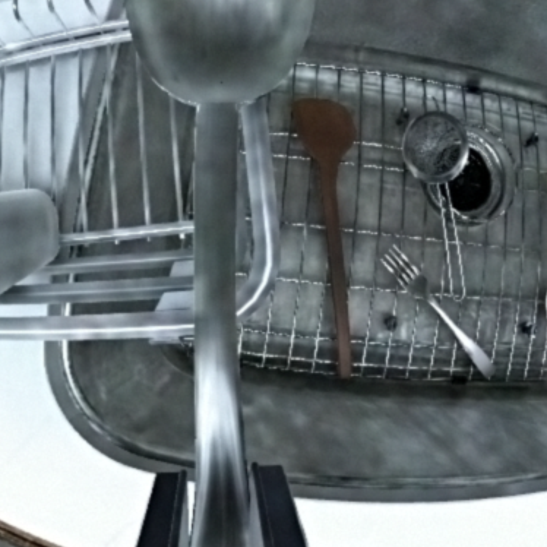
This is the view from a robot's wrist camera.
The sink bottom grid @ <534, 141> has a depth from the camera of 443 millimeters.
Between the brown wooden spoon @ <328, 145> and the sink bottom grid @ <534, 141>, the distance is 279 millimeters.
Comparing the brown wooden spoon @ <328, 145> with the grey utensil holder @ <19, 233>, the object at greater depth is the brown wooden spoon.
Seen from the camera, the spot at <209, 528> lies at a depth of 77 millimeters.
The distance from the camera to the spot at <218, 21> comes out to 90 millimeters.
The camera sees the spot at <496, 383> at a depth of 452 millimeters.
